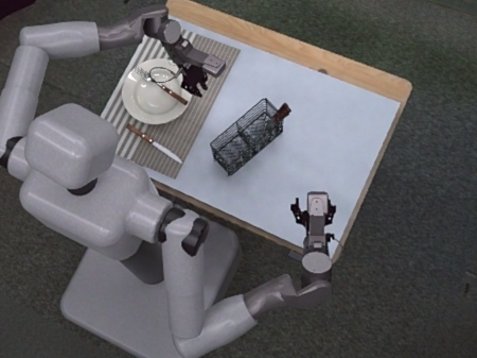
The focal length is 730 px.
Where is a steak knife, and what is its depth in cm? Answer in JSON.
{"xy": [128, 125], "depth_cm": 219.2}
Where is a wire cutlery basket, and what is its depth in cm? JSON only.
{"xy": [242, 134], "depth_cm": 205.7}
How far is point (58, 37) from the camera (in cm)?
178.9
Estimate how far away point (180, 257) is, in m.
1.535
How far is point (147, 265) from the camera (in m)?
2.166
